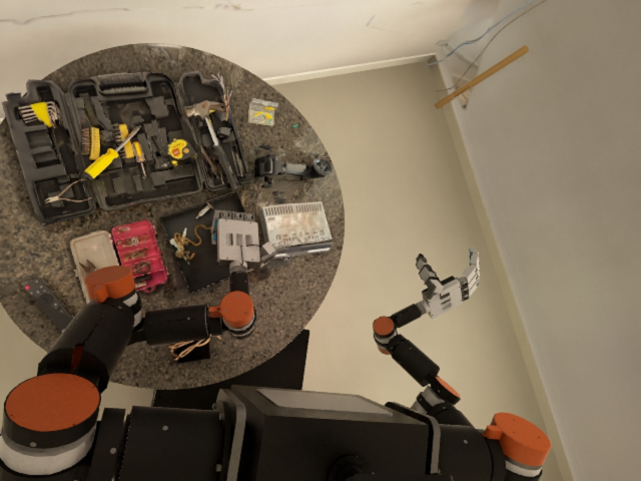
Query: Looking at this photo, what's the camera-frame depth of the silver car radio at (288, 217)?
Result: ~1.3 m.
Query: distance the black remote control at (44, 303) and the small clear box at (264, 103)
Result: ~0.8 m.
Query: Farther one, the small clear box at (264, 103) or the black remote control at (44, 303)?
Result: The small clear box.
